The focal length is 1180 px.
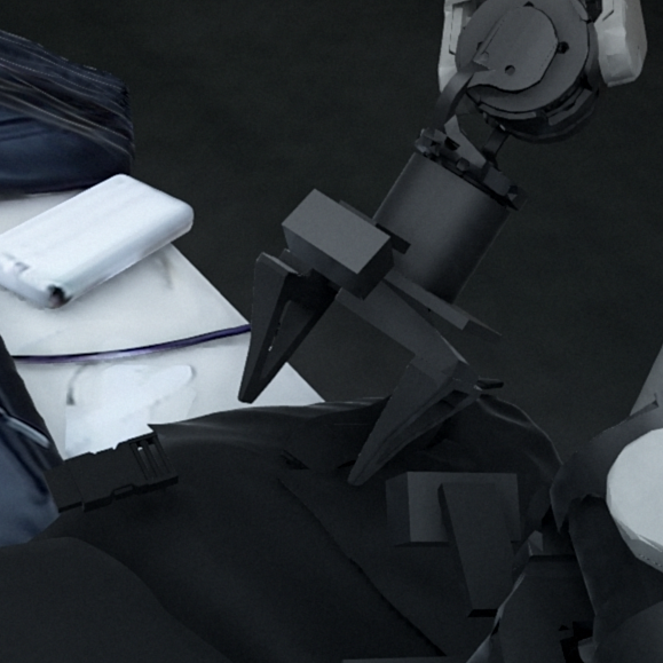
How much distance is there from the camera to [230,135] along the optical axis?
8.097ft

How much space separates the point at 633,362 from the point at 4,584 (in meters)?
1.74

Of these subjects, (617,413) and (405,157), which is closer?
(617,413)

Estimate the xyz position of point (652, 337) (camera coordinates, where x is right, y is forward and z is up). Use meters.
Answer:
(0.595, 2.194, -0.011)

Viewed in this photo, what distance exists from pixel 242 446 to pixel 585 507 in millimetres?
389

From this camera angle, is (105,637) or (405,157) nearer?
(105,637)

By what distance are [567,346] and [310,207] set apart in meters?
1.68

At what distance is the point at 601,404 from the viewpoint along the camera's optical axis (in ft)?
6.62

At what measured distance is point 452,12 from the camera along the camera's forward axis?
0.62 meters

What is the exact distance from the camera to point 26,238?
0.83m

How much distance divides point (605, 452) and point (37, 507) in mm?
436

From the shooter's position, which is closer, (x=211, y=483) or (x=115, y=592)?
(x=115, y=592)

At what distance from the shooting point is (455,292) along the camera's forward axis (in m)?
0.58

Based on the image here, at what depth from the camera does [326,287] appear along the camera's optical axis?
0.62 metres

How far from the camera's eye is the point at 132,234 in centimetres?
85.6

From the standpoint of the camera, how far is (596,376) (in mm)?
2074

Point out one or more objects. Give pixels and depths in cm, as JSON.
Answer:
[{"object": "white power bank", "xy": [72, 236], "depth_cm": 84.1}, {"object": "dark cord", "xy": [46, 358], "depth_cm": 76.7}]

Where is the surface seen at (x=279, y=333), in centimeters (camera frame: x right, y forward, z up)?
(-2.7, 62.6, -0.1)
